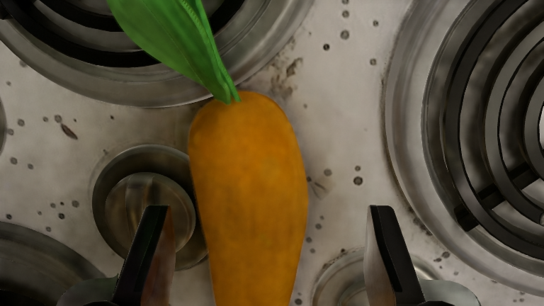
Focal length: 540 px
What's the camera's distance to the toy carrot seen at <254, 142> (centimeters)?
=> It's roughly 15.7 cm from the lens.
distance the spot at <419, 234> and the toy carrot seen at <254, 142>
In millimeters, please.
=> approx 78 mm
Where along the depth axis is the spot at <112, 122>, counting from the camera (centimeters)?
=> Its depth is about 20.4 cm.
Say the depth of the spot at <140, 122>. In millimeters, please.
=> Around 202 mm.
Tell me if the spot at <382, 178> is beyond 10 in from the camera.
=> no
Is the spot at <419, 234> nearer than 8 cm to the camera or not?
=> no
